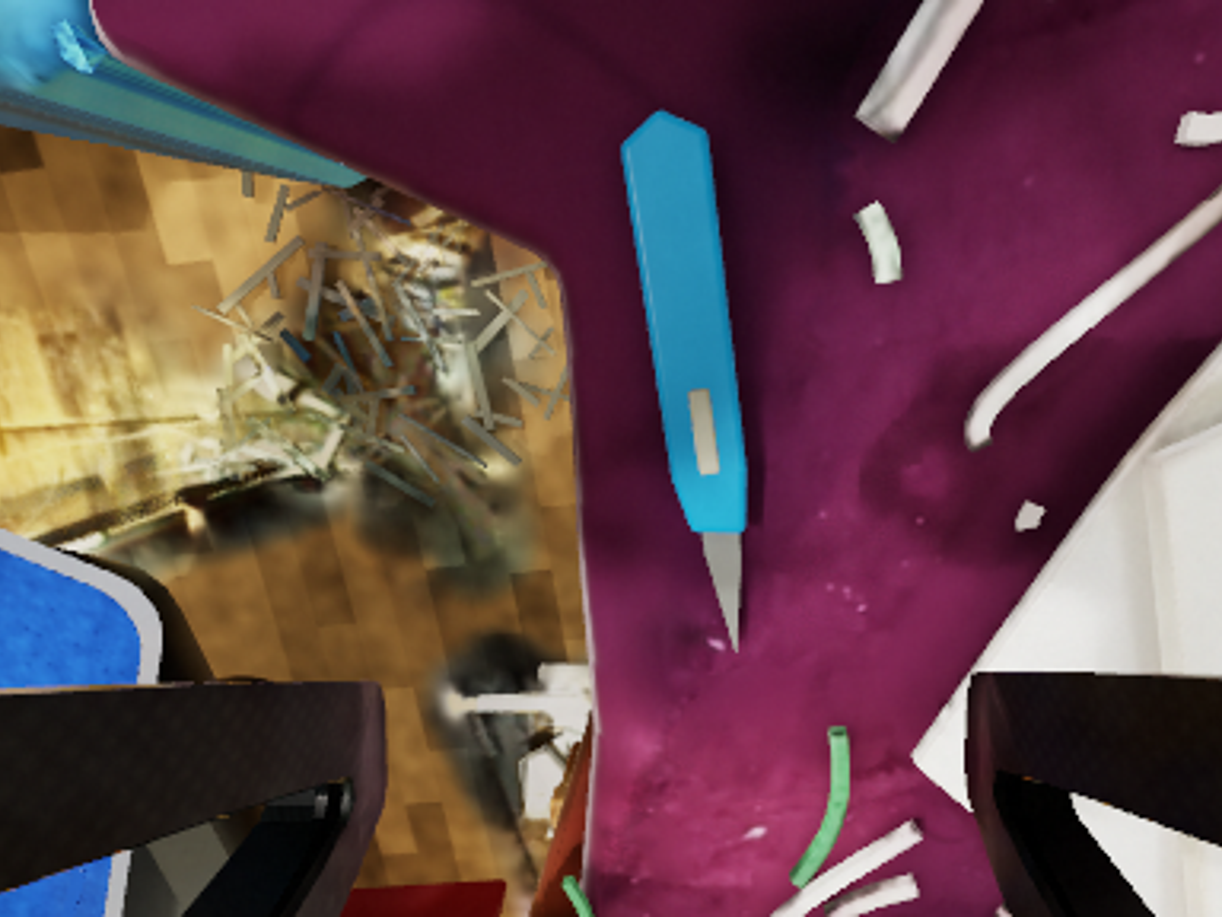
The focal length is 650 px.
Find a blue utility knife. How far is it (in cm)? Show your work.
Location: (695, 370)
Opposite edges: (660, 111), (723, 614)
Size in the image = √((723 - 660)² + (614 - 111)²) = 507 px
Physical size ≈ 16.1 cm
Depth = focal length · physical size / size in the image = 650 · 16.1 / 507 = 20.6 cm
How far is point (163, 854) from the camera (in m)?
0.312
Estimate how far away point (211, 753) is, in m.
0.043
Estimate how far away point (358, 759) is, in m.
0.062
